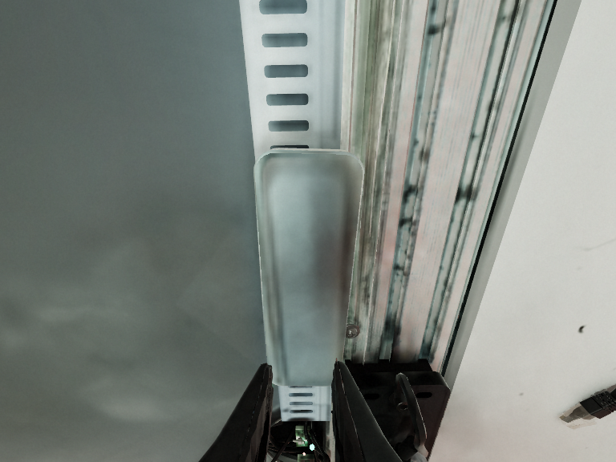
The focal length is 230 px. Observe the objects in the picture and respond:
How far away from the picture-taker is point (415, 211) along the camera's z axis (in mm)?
133

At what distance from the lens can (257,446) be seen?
6.3 centimetres

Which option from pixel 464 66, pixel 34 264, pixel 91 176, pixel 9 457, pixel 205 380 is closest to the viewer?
pixel 464 66

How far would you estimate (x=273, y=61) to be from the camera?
10.2 cm

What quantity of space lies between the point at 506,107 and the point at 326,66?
8.9 centimetres

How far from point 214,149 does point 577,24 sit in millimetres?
167

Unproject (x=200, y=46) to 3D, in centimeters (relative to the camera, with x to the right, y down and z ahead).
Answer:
(-4.7, -8.2, 10.4)

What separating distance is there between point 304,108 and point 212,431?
279mm

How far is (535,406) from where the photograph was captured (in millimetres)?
195

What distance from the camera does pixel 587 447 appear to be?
21.9cm

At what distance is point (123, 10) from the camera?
0.325ft

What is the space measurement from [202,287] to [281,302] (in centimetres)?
6.2

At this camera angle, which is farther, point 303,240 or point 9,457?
point 9,457

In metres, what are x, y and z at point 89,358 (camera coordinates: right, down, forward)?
(-0.168, 0.097, 0.180)

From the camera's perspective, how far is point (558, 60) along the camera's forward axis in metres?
0.103

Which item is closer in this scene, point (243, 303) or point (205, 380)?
point (243, 303)

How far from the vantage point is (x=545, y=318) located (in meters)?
0.158
